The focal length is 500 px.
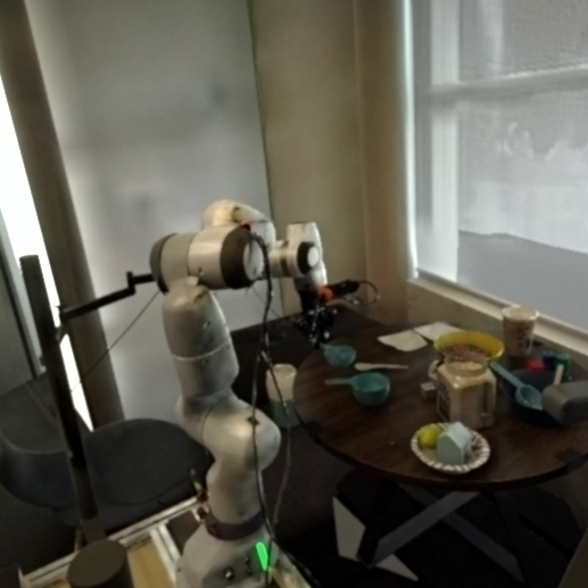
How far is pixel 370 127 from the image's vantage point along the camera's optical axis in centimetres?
263.9

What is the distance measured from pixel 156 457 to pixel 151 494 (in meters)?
0.23

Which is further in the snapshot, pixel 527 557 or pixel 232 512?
pixel 527 557

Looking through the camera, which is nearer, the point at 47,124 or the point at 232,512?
the point at 232,512

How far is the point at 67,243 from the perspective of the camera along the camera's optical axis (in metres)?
2.26

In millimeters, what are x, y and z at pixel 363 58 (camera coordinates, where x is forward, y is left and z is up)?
(2547, -356, 1212)

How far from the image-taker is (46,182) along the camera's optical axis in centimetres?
214.9

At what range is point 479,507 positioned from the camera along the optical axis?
4.889 ft

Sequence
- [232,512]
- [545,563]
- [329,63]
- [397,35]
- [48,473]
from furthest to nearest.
[329,63], [397,35], [48,473], [545,563], [232,512]

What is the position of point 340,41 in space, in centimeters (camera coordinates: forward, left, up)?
(254.3, -23.9, 130.1)

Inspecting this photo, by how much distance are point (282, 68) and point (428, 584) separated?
222.4 centimetres

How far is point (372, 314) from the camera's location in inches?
121.33

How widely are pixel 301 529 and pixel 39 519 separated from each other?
58.90 inches

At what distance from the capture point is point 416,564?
1327mm

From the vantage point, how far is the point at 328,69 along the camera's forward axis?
255.8 cm

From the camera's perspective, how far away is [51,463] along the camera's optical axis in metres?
2.06

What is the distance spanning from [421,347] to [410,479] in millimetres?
572
